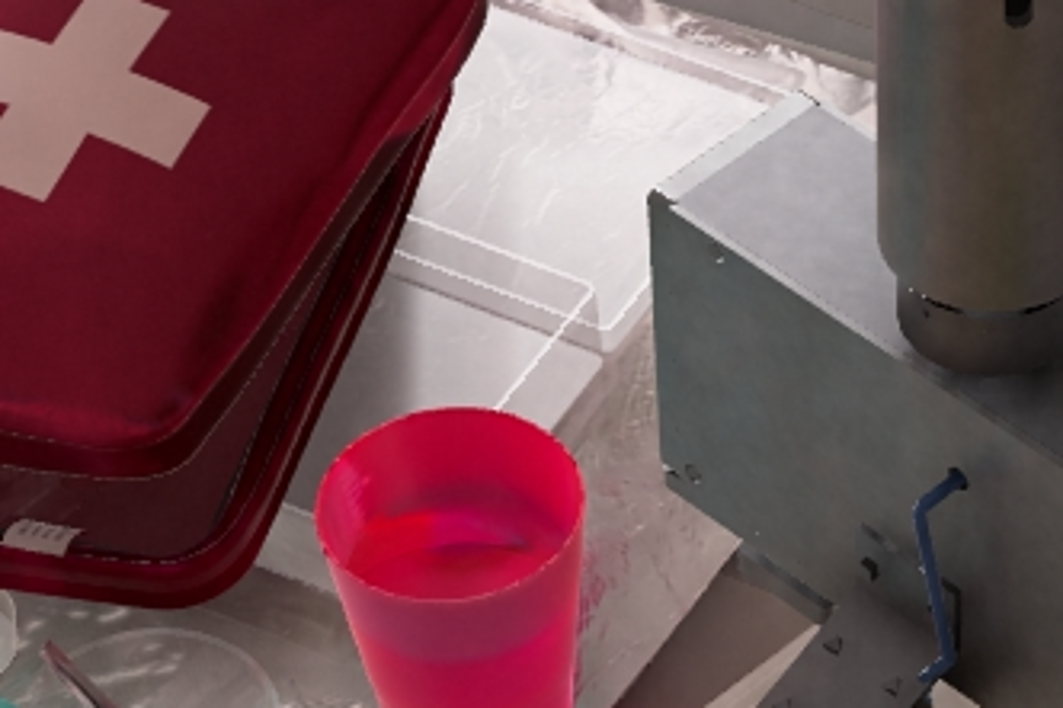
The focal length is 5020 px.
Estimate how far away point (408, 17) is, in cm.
134.6
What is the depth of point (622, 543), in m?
1.336
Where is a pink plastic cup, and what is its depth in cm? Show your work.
Location: (405, 510)
Edges: (356, 637), (582, 556)
Size in the image = √((582 - 356)² + (637 - 556)²) = 240 px
Physical size ≈ 6.0 cm
Depth = focal length × physical size / size in the image = 5020 × 6.0 / 240 = 125.5 cm
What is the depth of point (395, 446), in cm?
125.2
